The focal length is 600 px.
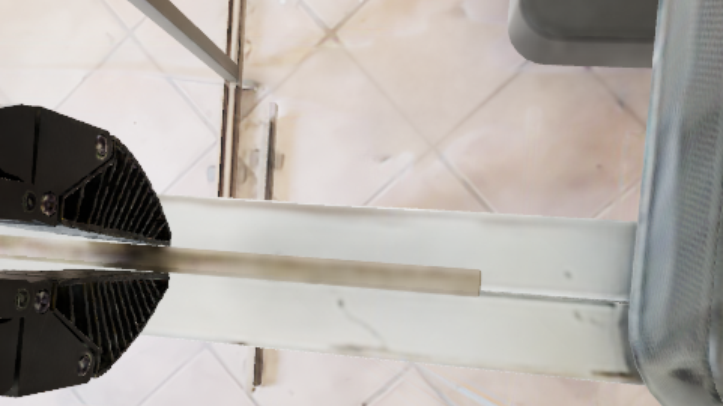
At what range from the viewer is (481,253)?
24.9 centimetres

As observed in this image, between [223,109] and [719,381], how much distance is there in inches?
44.70

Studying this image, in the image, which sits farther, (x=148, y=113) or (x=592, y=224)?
(x=148, y=113)

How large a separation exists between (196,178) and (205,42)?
0.308 meters

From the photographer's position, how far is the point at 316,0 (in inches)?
48.93

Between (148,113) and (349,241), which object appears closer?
(349,241)

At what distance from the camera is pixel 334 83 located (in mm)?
1226

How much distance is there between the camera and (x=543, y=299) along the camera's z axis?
0.803ft

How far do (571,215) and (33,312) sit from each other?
1.137m

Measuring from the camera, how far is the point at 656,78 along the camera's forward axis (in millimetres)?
237

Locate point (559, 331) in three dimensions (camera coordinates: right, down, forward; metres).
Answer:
(0.080, 0.053, 0.243)

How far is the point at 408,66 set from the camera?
1213 millimetres

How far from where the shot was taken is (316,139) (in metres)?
1.221

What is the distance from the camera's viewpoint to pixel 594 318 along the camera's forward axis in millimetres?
242

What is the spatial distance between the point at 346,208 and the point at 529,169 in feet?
3.197

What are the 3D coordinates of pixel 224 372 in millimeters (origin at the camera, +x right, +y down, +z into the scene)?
(-288, 355, 1203)

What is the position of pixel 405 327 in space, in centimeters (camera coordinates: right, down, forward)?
(1.8, 5.3, 24.9)

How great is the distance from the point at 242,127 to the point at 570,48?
632mm

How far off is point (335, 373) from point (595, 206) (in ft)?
1.952

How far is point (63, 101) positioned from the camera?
50.59 inches
